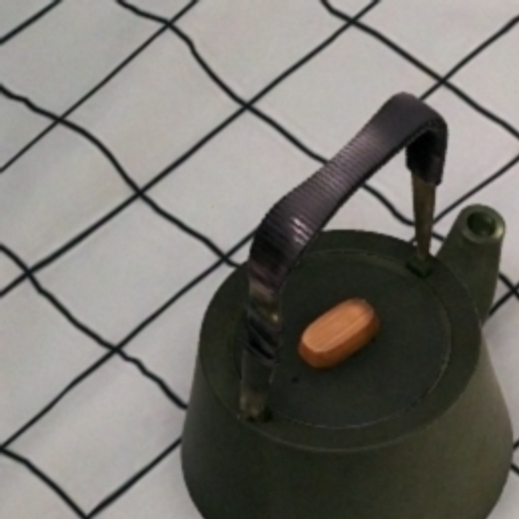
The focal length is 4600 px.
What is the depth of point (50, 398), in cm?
135.6
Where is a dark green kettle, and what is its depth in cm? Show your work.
Pixel: (310, 492)
Opposite edges: (197, 344), (483, 333)
Size in the image = sqrt((483 - 197)^2 + (344 - 333)^2) = 286 px
Physical size ≈ 8.1 cm
Distance = focal length * physical size / size in the image = 4600 * 8.1 / 286 = 130.3 cm
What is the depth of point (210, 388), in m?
1.29
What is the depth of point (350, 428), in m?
1.29
